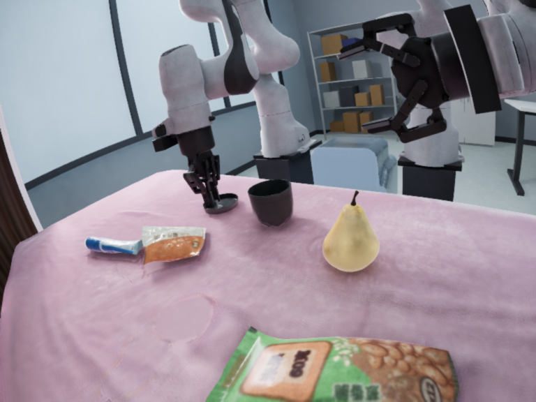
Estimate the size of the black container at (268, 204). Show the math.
Actual size: about 7.1 cm
Edges: (252, 208), (293, 198)
Size in the image = sqrt((293 - 252)^2 + (208 - 198)^2) = 42 px
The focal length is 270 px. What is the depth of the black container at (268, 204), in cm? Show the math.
Depth = focal length * actual size / size in the image = 270 * 7.1 / 42 = 45.6 cm
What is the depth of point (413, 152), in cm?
59.3
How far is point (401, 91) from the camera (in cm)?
25.3
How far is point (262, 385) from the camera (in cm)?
17.2
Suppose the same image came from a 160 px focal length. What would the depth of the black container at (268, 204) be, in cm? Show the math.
Depth = focal length * actual size / size in the image = 160 * 7.1 / 42 = 27.0 cm
